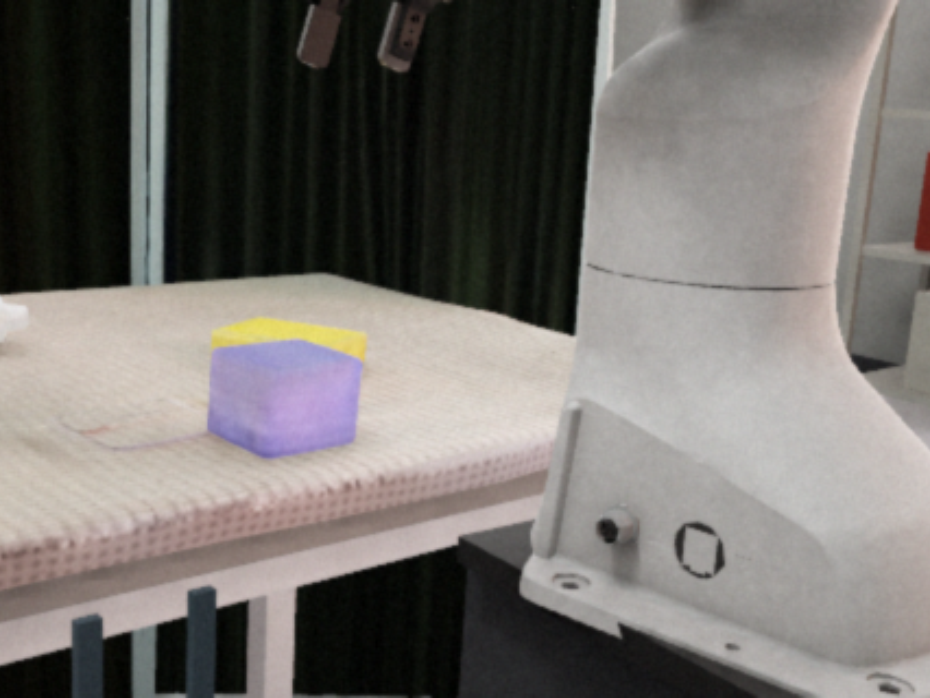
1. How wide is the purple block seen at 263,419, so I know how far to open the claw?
roughly 9.2 cm
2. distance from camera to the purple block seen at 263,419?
69.5 cm from the camera.
